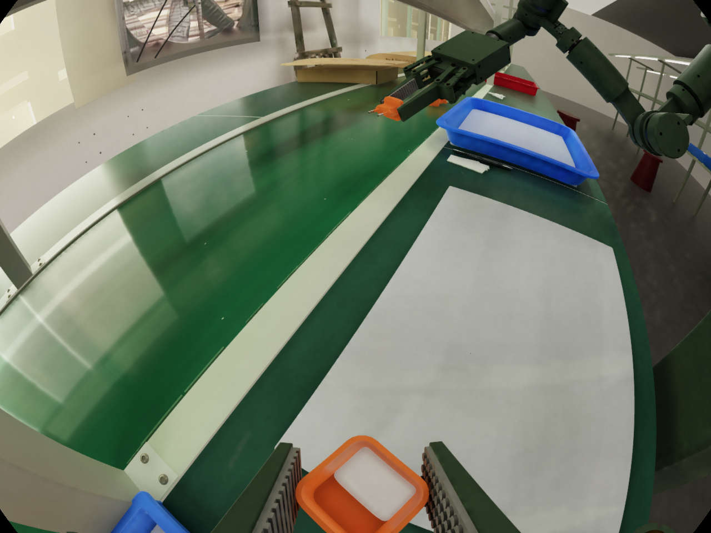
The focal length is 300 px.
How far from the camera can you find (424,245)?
1.034ft

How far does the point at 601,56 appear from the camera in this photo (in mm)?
281

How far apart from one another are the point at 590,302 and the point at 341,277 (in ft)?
0.898

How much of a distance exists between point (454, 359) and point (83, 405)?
33.8cm

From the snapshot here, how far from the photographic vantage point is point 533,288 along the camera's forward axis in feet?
0.878

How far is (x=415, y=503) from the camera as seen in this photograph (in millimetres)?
72

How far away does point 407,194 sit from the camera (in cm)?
40.0

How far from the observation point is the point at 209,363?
21.2 cm

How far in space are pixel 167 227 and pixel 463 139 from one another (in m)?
0.528

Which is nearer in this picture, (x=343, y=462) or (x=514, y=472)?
(x=343, y=462)

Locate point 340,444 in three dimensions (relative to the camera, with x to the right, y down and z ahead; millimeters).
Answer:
(-10, 117, 171)

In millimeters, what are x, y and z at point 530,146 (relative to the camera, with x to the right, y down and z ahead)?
(398, -273, 555)

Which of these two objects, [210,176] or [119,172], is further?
[119,172]

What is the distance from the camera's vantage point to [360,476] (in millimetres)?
77

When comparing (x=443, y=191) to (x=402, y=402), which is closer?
(x=402, y=402)

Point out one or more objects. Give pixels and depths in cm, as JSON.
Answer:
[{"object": "red tray", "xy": [514, 83], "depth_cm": 134.0}, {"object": "small orange box", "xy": [346, 482], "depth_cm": 7.6}, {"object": "blue tray", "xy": [525, 157], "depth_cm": 46.0}, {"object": "flat cardboard box", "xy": [379, 76], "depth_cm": 103.5}]

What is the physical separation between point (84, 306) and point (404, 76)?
63.05 inches

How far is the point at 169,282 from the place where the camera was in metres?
0.284
